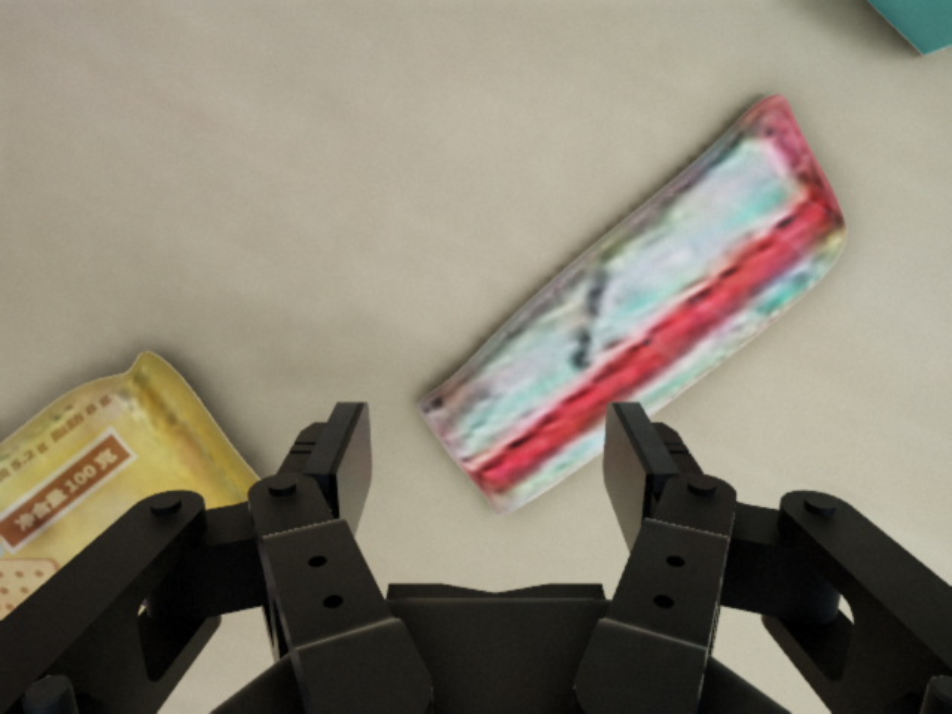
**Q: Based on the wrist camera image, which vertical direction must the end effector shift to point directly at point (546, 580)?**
Go down.

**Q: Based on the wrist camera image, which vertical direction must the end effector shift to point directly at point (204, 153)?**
Go up.

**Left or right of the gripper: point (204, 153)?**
Easy: left.

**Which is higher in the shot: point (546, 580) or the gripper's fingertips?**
In the shot, the gripper's fingertips appear higher than point (546, 580).

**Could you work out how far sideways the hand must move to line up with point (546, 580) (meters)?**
Looks like 0.024 m right.

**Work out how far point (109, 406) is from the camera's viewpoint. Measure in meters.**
Roughly 0.230 m.

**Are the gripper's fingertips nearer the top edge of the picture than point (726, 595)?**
Yes.

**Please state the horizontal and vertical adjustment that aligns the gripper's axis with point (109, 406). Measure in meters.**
Move the gripper 0.124 m left and 0.018 m down.

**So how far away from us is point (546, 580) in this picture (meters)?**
It's roughly 0.266 m from the lens.

